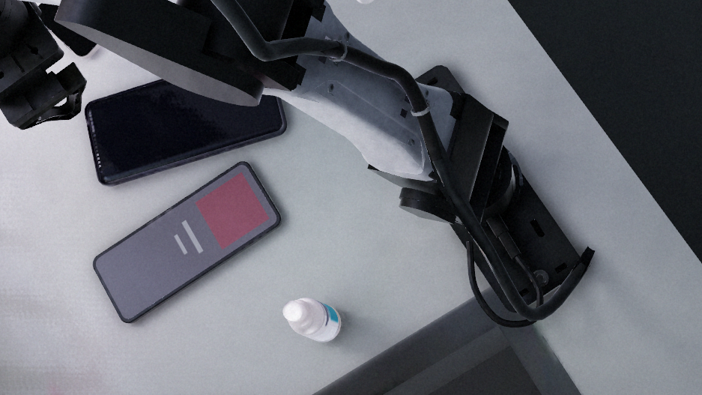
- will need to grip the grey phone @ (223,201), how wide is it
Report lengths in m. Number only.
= 0.065
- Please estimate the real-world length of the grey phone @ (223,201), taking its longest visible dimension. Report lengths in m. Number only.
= 0.156
